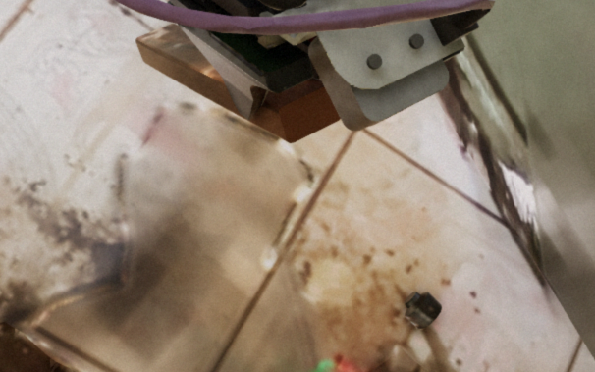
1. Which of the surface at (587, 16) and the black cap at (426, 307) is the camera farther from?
The black cap at (426, 307) is deeper.
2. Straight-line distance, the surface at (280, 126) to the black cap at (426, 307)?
roughly 0.325 meters
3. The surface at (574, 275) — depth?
Somewhere near 0.700 meters.
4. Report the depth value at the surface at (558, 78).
I'd estimate 0.594 meters.
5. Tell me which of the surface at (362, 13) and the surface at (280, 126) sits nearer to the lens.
That would be the surface at (362, 13).
